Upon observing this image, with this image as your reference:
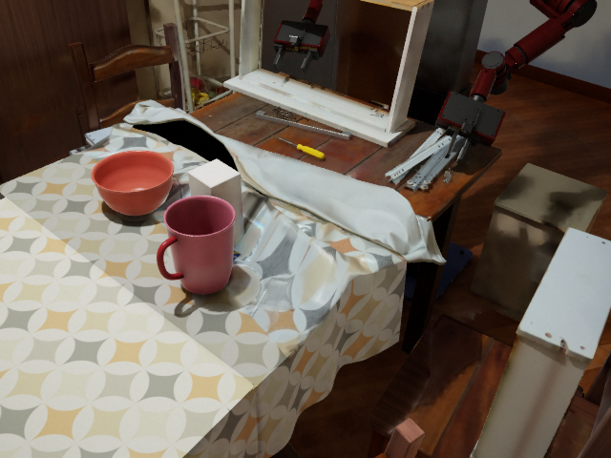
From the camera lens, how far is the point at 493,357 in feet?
4.652

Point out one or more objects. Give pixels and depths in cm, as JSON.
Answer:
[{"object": "orange bowl", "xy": [126, 193], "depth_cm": 119.1}, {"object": "chair", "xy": [109, 65], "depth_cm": 184.1}, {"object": "pinkish-red mug", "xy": [195, 237], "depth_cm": 97.7}, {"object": "cream wire rack", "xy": [193, 86], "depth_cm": 310.5}, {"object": "silver bar handle", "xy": [334, 134], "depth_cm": 159.5}]

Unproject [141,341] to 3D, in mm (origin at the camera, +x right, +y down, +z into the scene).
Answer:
(-278, 190, 991)

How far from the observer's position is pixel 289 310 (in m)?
1.061

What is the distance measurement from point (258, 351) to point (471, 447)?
0.548 m

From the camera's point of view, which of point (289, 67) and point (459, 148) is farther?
point (289, 67)

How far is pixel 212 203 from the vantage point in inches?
42.45

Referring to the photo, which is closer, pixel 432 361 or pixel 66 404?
pixel 66 404

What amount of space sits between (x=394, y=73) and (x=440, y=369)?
2.241 metres

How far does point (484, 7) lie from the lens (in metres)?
1.795

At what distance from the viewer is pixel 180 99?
2.077 metres

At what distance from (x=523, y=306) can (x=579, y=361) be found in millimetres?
1311

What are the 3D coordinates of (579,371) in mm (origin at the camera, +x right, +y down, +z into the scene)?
(444, 231, 946)

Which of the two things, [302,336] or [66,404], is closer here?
[66,404]

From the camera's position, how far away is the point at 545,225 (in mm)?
1981

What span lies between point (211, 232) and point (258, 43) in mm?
920

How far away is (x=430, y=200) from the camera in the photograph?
137.4 centimetres

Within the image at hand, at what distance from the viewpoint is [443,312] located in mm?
2201
